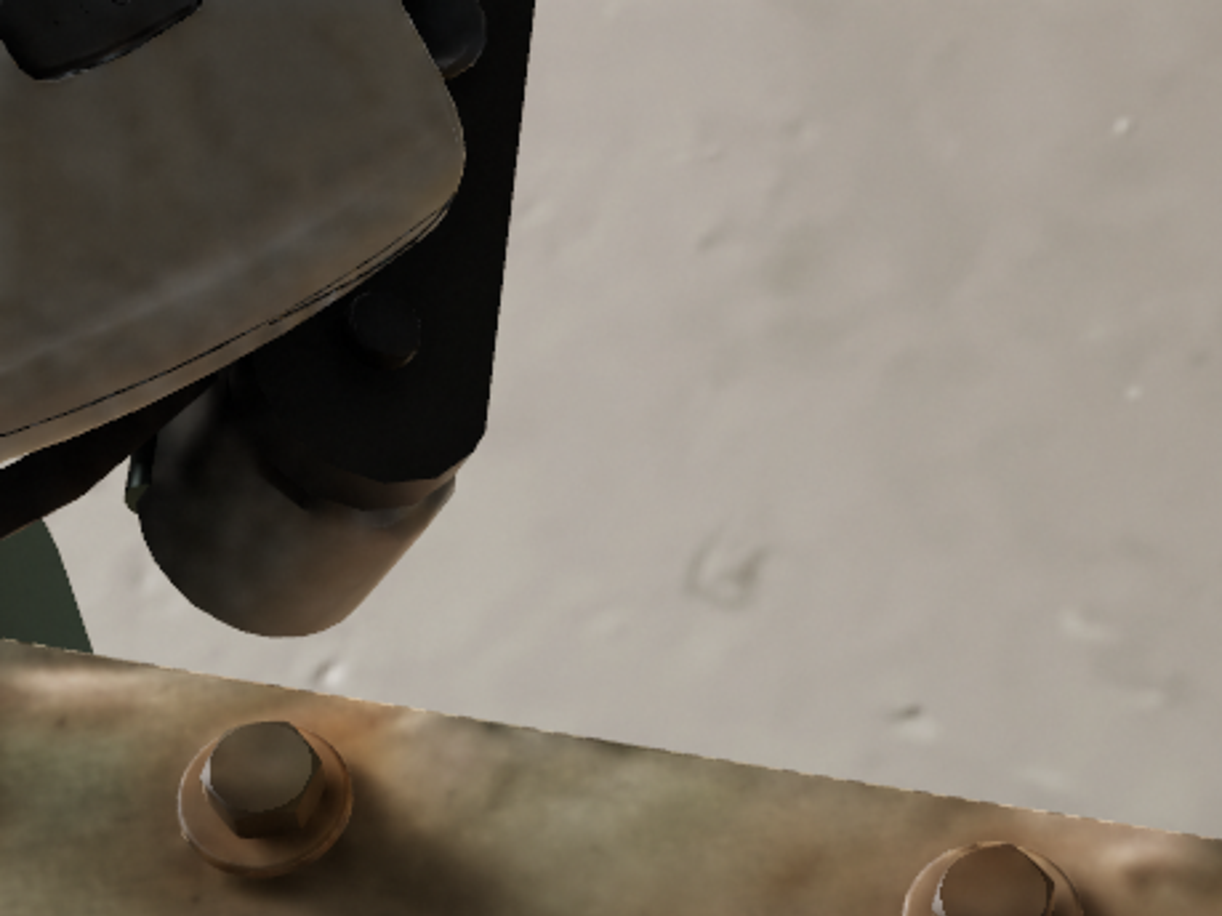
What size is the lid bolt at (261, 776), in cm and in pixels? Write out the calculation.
Actual span ≈ 1.7 cm
Edge pixels: (224, 732), (303, 826)
Span in pixels = sqrt((303 - 224)^2 + (826 - 732)^2) = 123 px
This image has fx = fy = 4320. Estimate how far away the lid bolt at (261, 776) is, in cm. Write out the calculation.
Depth = focal length * actual span / span in pixels = 4320 * 1.7 / 123 = 59.7 cm
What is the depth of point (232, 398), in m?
0.443
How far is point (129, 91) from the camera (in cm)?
40.8
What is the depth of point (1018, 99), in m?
1.969
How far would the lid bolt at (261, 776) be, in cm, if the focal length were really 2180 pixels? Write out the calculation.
Depth = focal length * actual span / span in pixels = 2180 * 1.7 / 123 = 30.1 cm
